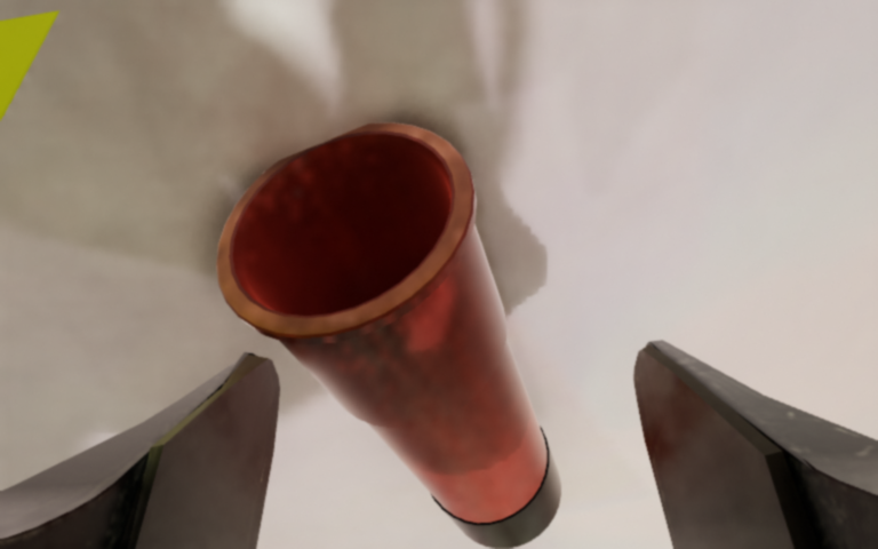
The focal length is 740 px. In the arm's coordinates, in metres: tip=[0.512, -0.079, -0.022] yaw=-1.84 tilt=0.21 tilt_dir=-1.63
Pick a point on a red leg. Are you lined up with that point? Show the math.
Red leg: pixel (327, 249)
Spot straight below the gripper: (422, 253)
Error right in the image ≈ -0.020 m
Error up in the image ≈ 0.007 m
Image right, in the arm's axes = (cos(yaw), sin(yaw)) = (cos(-1.84), sin(-1.84)) = (-0.266, -0.964)
Image up, in the arm's axes = (-sin(yaw), cos(yaw)) = (0.964, -0.266)
Move = error right · image right + error up · image up = -0.020 · (-0.266, -0.964) + 0.007 · (0.964, -0.266) = (0.012, 0.017) m
New position = tip + move = (0.512, -0.079) + (0.012, 0.017) = (0.524, -0.062) m
Length of the move = √(0.012² + 0.017²) = 0.021 m
Lined up (within 0.02 m)? 0.021 ≥ 0.02, so no
